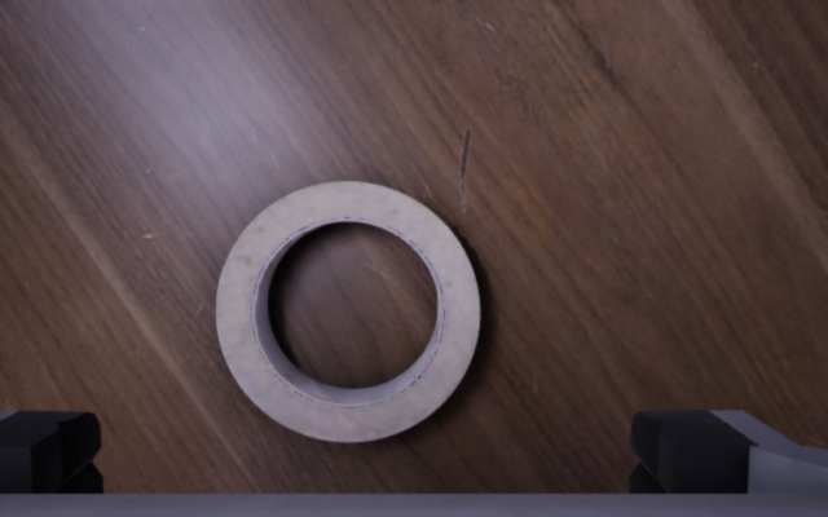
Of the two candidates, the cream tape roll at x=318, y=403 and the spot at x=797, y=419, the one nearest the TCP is the cream tape roll at x=318, y=403.
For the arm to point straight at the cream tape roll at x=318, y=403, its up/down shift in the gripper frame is 49 mm down.
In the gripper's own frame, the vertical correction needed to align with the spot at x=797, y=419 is 64 mm down.
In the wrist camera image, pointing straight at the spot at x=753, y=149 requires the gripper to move up.
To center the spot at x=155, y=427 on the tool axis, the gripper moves 115 mm left and 67 mm down.
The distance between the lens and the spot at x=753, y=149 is 303 mm.
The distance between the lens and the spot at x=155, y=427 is 312 mm.
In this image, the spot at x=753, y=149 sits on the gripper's right.
